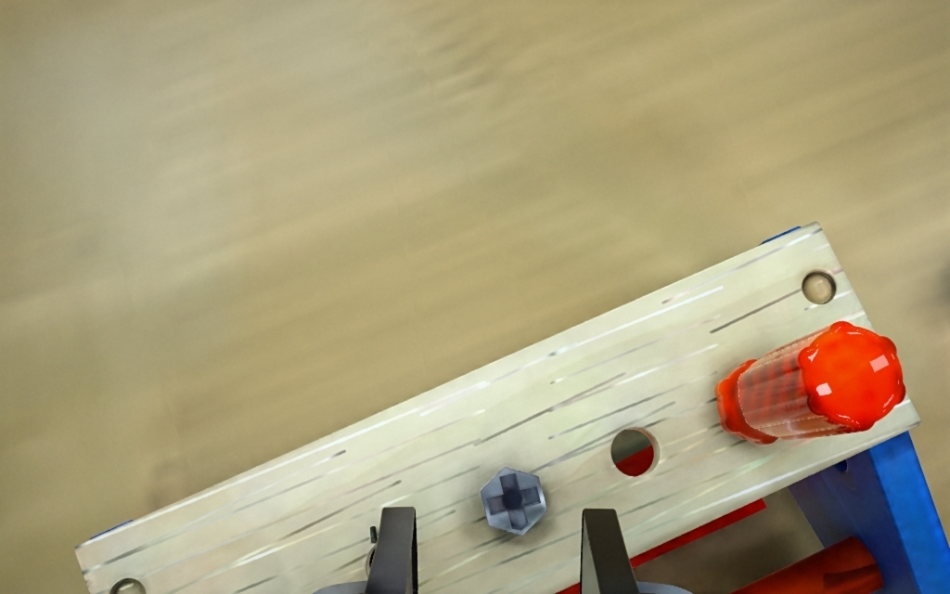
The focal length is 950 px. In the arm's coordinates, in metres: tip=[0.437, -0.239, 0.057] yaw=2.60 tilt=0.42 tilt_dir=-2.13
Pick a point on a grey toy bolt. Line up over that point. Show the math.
Grey toy bolt: at (514, 509)
Where the gripper would land: (489, 533)
Gap right in the image ~ 0.008 m
Gap up in the image ~ 0.007 m
Image right, in the arm's axes = (cos(yaw), sin(yaw)) = (cos(2.60), sin(2.60)) = (-0.857, 0.516)
Image up, in the arm's axes = (-sin(yaw), cos(yaw)) = (-0.516, -0.857)
Move = gap right * image right + gap up * image up = 0.008 * (-0.857, 0.516) + 0.007 * (-0.516, -0.857) = (-0.010, -0.002) m
Target = tip + move = (0.437, -0.239) + (-0.010, -0.002) = (0.427, -0.241) m
Distance to move = sqrt((-0.010)**2 + (-0.002)**2) = 0.010 m
Lined up already (within 0.02 m)? 0.010 < 0.02, so yes
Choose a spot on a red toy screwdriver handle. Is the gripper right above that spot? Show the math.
Red toy screwdriver handle: at (845, 373)
Where the gripper would land: (489, 533)
Gap right in the image ~ 0.078 m
Gap up in the image ~ 0.040 m
Image right, in the arm's axes = (cos(yaw), sin(yaw)) = (cos(2.60), sin(2.60)) = (-0.857, 0.516)
Image up, in the arm's axes = (-sin(yaw), cos(yaw)) = (-0.516, -0.857)
Move = gap right * image right + gap up * image up = 0.078 * (-0.857, 0.516) + 0.040 * (-0.516, -0.857) = (-0.087, 0.006) m
Target = tip + move = (0.437, -0.239) + (-0.087, 0.006) = (0.350, -0.233) m
Distance to move = sqrt((-0.087)**2 + 0.006**2) = 0.087 m
Lined up (within 0.02 m)? 0.087 >= 0.02, so no
